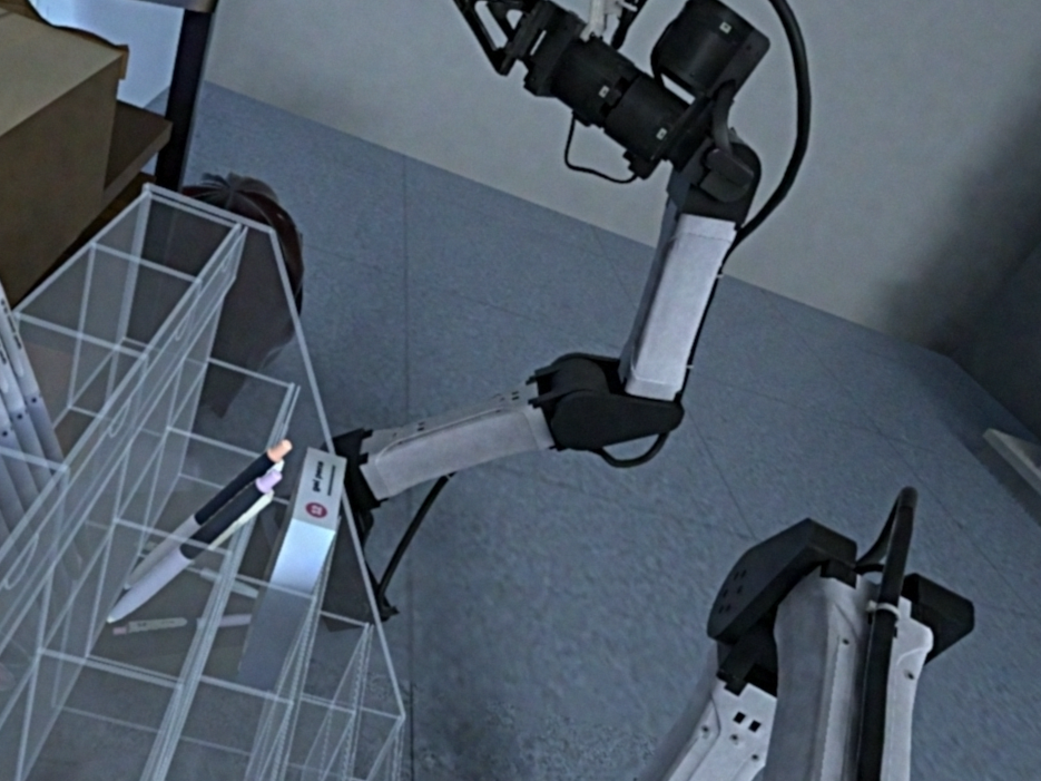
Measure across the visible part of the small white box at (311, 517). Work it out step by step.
True size ≈ 9.4 cm
Endpoints: (287, 588), (333, 454)
Apparent size = sqrt((333 - 287)^2 + (588 - 454)^2) = 142 px
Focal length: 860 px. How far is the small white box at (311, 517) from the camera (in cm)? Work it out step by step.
Depth = focal length * true size / apparent size = 860 * 9.4 / 142 = 56.9 cm
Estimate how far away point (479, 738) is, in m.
0.87
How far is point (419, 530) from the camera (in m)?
1.11
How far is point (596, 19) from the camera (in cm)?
67.8
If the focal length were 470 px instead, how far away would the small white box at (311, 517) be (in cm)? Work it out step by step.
Depth = focal length * true size / apparent size = 470 * 9.4 / 142 = 31.1 cm
